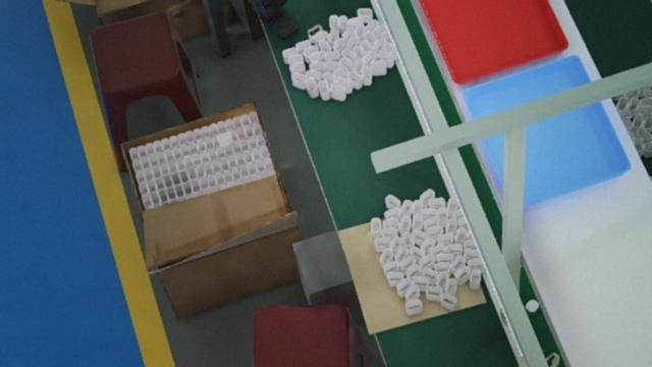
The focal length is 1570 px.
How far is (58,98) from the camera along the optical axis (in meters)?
5.854

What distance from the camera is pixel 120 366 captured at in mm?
5324

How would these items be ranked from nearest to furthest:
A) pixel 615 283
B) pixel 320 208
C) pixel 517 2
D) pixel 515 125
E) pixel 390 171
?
1. pixel 515 125
2. pixel 615 283
3. pixel 517 2
4. pixel 390 171
5. pixel 320 208

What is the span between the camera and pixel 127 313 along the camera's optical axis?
213.19 inches

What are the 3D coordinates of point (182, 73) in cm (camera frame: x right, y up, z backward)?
(-48.8, 37.3, -536.1)

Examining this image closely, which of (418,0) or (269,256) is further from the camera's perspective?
(269,256)

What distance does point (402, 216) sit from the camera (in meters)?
4.605

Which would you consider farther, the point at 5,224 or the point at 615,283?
the point at 5,224

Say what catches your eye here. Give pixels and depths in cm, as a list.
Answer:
- plastic stool [126, 48]: 537.8 cm
- tan sheet [381, 305]: 452.4 cm
- cardboard box [188, 248]: 508.1 cm

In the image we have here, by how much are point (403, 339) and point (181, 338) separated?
3.725ft

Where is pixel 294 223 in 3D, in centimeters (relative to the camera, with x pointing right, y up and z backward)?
(-10.0, -12.9, -504.6)

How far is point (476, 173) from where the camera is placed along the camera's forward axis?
185.38 inches

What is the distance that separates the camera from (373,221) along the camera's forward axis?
182.14 inches

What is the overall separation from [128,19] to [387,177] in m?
1.249

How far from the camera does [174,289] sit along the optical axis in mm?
5185

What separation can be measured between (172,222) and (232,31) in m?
1.080

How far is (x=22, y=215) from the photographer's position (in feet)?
18.477

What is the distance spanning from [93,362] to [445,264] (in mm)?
1443
